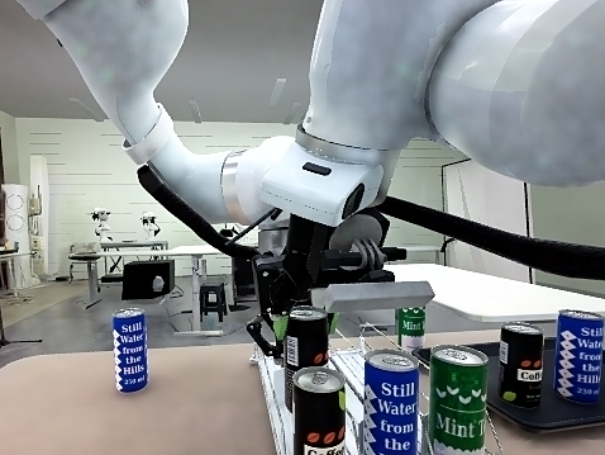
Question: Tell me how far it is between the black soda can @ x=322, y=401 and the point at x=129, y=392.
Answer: approx. 15.6 inches

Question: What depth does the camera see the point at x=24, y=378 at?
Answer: approx. 22.2 inches

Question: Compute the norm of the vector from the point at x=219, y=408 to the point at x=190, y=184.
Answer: approx. 13.4 inches

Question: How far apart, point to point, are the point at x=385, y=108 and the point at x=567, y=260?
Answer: approx. 6.4 inches

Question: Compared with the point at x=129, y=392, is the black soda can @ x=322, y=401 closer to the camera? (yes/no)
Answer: yes

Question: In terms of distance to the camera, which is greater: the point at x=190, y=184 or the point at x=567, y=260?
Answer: the point at x=190, y=184

